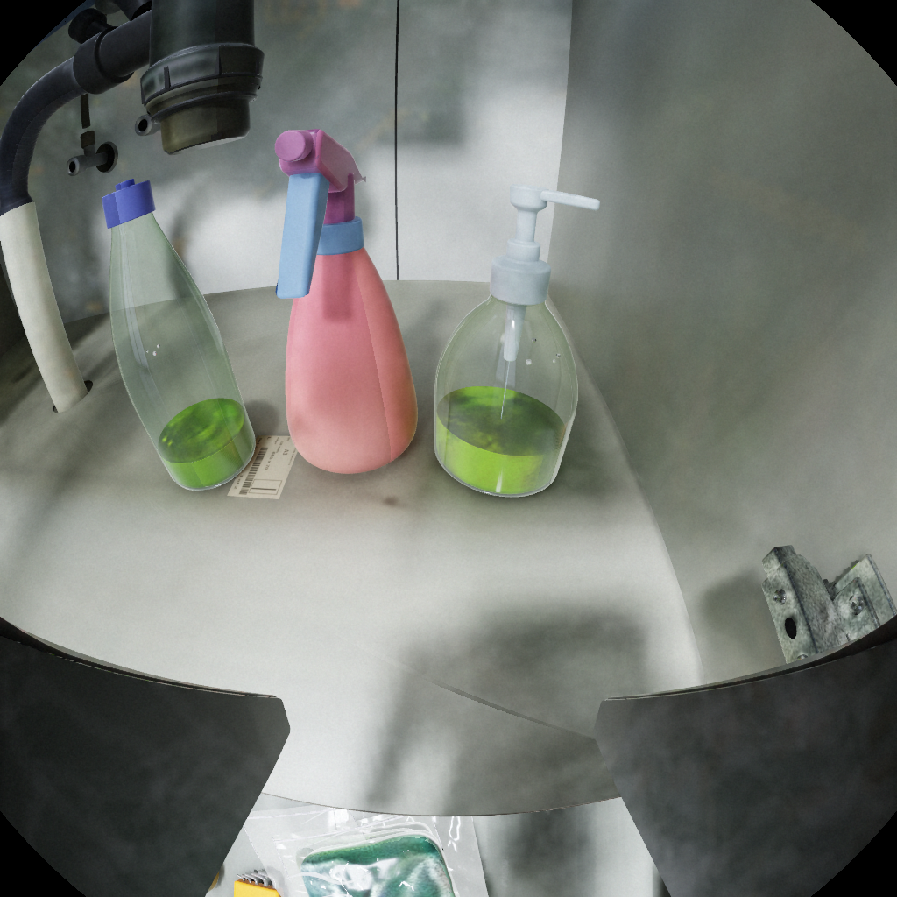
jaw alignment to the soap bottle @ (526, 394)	Right: 39 millimeters and up: 74 millimeters.
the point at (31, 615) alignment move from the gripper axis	Left: 278 millimeters and down: 57 millimeters.
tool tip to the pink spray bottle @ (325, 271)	191 millimeters.
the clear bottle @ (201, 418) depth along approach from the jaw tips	135 millimeters.
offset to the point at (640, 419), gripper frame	Right: 137 millimeters, up: 61 millimeters and forward: 192 millimeters.
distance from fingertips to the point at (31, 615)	290 millimeters.
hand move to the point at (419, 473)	Left: 17 millimeters, up: 24 millimeters and forward: 186 millimeters.
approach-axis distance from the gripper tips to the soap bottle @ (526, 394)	125 millimeters.
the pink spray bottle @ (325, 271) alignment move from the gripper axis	Left: 59 millimeters and up: 137 millimeters.
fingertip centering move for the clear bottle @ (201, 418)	Left: 142 millimeters and up: 64 millimeters.
